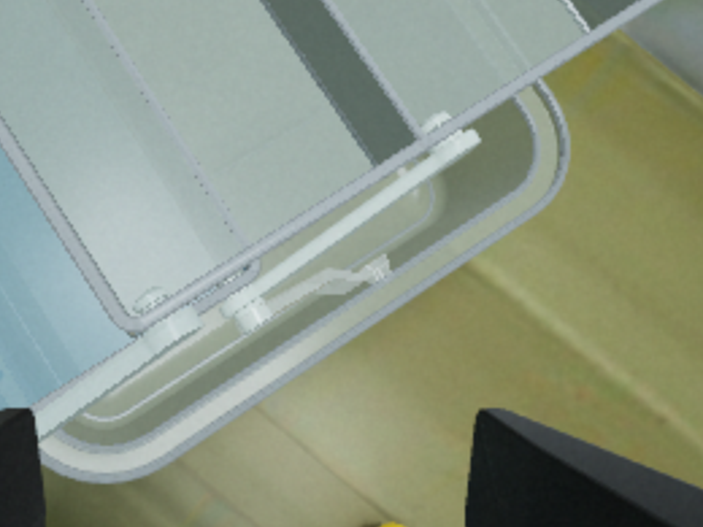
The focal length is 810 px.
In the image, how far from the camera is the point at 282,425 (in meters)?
0.249

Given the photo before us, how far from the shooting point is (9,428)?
0.227ft

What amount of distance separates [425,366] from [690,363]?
9.7 cm

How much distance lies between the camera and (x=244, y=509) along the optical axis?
0.791 ft

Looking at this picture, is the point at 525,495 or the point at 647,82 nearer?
the point at 525,495

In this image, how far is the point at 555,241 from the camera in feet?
0.950

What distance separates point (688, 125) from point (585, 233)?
63mm

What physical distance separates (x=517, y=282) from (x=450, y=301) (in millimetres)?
26

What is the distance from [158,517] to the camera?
0.233 metres

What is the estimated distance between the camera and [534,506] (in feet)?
0.214

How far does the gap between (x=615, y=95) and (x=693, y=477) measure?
0.136 m

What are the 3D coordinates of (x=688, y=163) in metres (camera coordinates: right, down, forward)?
(0.122, -0.037, 0.312)

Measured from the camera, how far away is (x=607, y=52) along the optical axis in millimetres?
312

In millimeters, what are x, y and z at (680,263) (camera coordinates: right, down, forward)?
(115, 0, 302)

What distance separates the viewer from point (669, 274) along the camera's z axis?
300 millimetres

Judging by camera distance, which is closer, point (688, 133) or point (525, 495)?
point (525, 495)

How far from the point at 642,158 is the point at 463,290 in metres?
0.088

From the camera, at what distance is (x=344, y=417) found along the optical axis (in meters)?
0.256

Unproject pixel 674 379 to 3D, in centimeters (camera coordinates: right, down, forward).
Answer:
(10.9, 4.0, 29.2)

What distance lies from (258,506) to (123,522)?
4.0 cm
